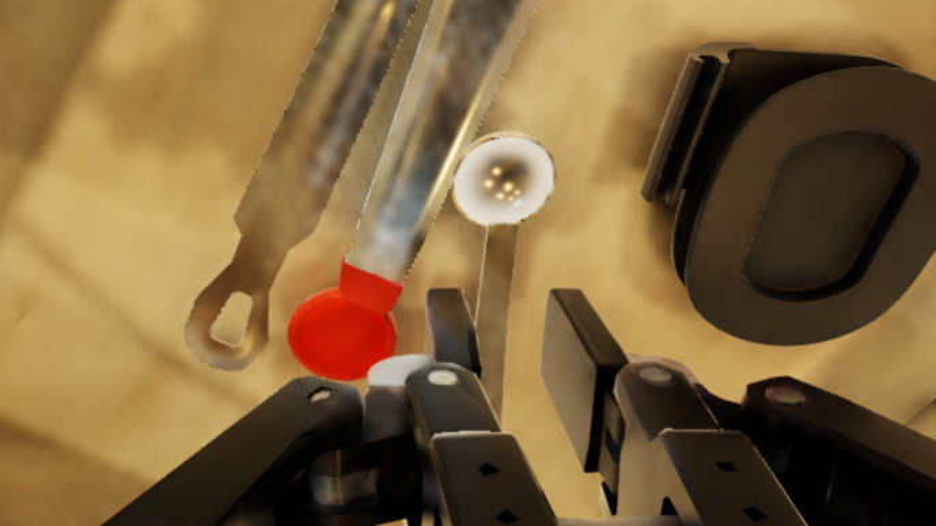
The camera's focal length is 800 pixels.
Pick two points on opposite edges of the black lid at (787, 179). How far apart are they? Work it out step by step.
True size ~ 6.5 cm
Edge pixels: (787, 49), (787, 346)
Size in the image = 346 - 49 = 297 px
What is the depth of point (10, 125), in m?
0.161
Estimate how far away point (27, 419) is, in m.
0.199
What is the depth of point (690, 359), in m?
0.202
